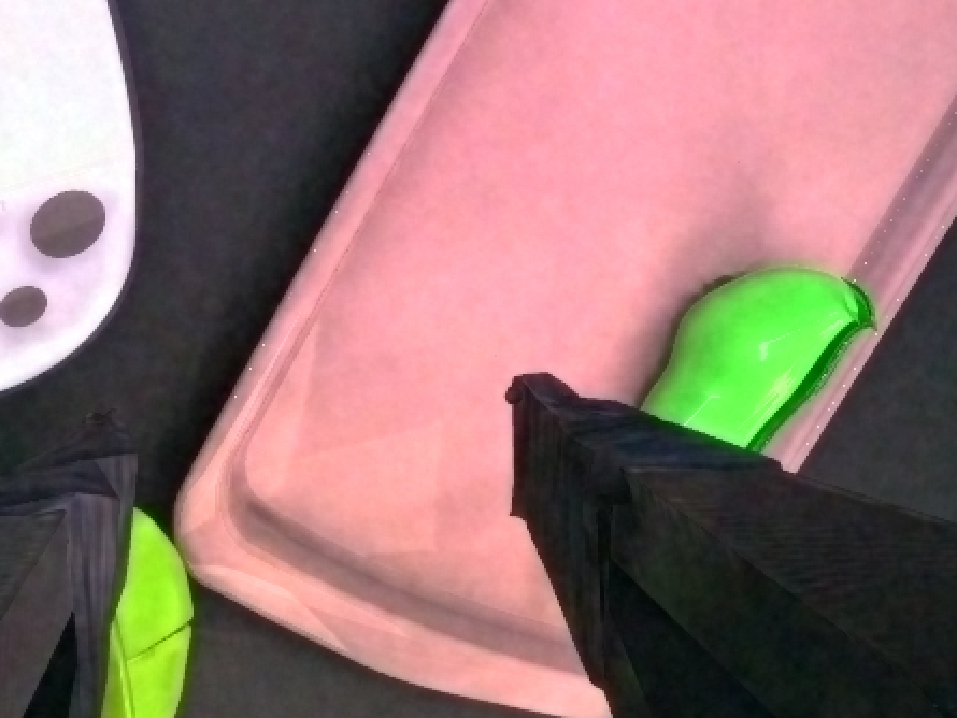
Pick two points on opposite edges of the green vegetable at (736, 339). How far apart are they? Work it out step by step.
Physical size ≈ 2.9 cm
Opposite edges: (696, 303), (793, 392)
Size in pixels = √((793 - 696)² + (392 - 303)²) = 132 px
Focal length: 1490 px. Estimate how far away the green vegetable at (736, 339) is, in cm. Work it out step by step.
Depth = focal length · physical size / size in pixels = 1490 · 2.9 / 132 = 32.7 cm
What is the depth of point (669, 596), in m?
0.114
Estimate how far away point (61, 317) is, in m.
0.253
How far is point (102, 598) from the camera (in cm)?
12.8
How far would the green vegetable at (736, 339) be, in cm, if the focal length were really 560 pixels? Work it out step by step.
Depth = focal length · physical size / size in pixels = 560 · 2.9 / 132 = 12.3 cm
